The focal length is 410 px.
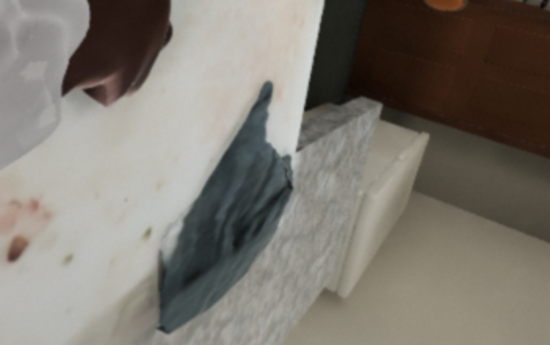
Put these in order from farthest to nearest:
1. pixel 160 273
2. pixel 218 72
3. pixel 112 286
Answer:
pixel 160 273 → pixel 218 72 → pixel 112 286

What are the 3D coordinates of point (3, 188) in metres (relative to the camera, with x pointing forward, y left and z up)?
(0.279, 0.173, -0.010)

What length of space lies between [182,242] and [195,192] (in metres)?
0.06

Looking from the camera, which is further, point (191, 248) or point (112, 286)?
point (191, 248)

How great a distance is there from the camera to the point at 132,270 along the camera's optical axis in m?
0.42

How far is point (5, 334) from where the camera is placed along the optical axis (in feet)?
1.05

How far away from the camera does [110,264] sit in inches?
15.34

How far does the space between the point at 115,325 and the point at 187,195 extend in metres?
0.14

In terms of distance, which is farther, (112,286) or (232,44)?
(232,44)

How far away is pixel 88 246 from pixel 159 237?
3.44 inches

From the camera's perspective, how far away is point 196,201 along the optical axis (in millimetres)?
470

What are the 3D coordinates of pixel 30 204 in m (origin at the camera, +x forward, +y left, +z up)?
(0.299, 0.168, -0.022)

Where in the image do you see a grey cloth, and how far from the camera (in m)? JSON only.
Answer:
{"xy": [209, 264], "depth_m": 0.517}

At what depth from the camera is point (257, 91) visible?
50.8 cm

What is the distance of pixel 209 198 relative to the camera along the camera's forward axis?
0.48 meters

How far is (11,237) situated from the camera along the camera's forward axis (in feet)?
0.97

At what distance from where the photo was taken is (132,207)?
0.39m

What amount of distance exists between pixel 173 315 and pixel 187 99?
0.872 feet
